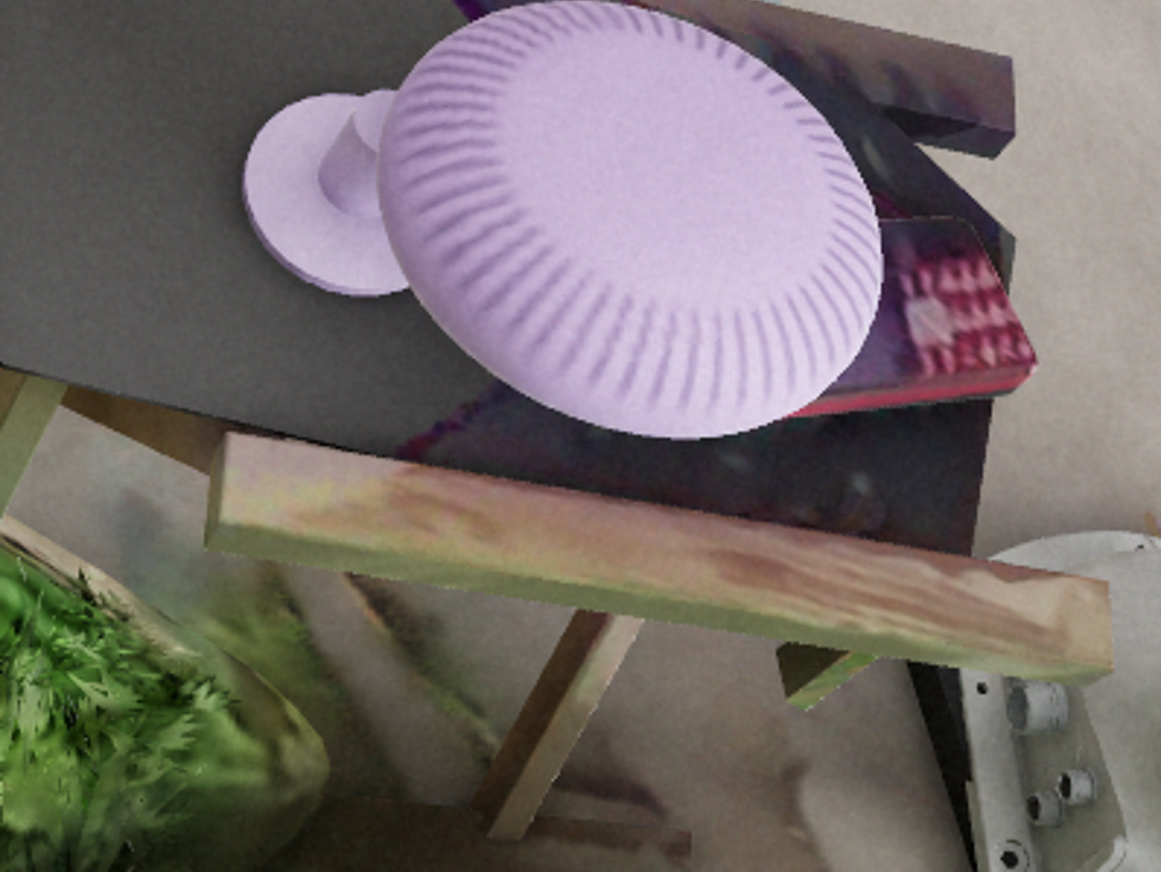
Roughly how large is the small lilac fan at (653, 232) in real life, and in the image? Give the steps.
Real size ≈ 16.6 cm
Opposite edges: (380, 90), (863, 341)
Apparent size = sqrt((863 - 380)^2 + (341 - 90)^2) = 544 px
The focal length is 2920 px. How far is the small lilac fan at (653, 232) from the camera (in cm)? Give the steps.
Distance from the camera = focal length * real size / apparent size = 2920 * 16.6 / 544 = 89.1 cm
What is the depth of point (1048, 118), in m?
1.51
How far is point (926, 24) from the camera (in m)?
1.51
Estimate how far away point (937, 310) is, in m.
0.99
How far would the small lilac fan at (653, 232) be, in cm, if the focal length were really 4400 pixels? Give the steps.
Distance from the camera = focal length * real size / apparent size = 4400 * 16.6 / 544 = 134.3 cm
